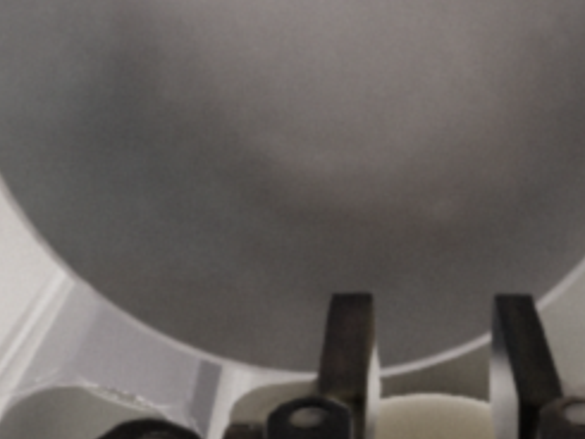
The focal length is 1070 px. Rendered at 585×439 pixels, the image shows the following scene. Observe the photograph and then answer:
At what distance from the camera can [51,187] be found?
10.95 inches

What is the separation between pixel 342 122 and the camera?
308mm

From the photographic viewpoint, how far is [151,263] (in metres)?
0.285

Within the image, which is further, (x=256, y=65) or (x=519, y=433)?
(x=256, y=65)

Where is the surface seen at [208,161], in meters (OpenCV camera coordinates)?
(-0.024, -0.017, 0.314)

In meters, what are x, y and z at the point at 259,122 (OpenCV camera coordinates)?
(-0.010, -0.028, 0.313)

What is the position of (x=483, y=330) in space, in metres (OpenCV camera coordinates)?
(0.044, 0.026, 0.246)

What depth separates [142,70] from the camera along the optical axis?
1.019 ft

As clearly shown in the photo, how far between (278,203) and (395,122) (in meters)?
0.041

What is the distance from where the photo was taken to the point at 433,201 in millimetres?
301

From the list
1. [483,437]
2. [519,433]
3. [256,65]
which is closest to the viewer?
[519,433]

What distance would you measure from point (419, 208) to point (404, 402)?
0.329ft

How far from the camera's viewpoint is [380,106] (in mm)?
305

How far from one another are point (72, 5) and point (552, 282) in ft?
0.491

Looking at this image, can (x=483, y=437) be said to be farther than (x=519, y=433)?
Yes

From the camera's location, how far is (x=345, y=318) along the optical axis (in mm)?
169

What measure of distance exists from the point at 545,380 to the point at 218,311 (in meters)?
0.142

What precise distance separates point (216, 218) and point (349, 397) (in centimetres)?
16.6

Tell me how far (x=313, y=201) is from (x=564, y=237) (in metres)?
0.084

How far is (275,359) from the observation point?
0.865ft

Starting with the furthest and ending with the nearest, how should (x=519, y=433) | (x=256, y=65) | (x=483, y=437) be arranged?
(x=483, y=437)
(x=256, y=65)
(x=519, y=433)

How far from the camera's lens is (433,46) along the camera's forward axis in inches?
11.69
